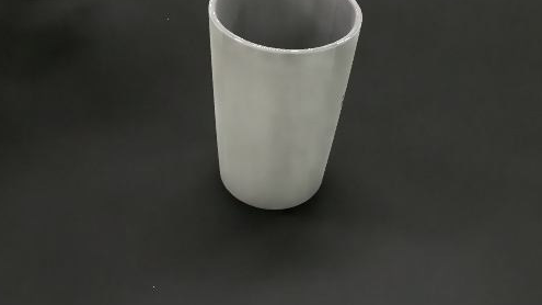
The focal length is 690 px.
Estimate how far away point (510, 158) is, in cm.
48.9
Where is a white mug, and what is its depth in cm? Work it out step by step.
Position in the image: (278, 22)
Edges: (213, 93), (346, 86)
Span in pixels = √((346 − 213)² + (93 − 86)²) = 133 px
Real span ≈ 7.7 cm
Depth = focal length × real span / span in pixels = 690 × 7.7 / 133 = 39.9 cm
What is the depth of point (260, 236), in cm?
42.3
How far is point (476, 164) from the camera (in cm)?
48.3
